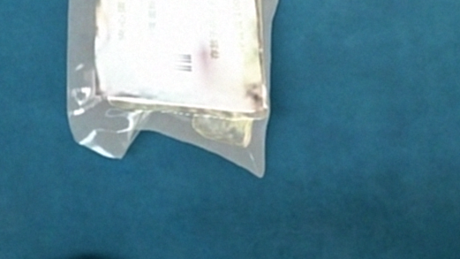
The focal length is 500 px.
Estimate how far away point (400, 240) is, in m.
0.313
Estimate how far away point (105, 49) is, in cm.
26.5
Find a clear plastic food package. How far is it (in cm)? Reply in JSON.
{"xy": [172, 64], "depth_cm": 26.6}
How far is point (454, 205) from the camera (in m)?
0.311
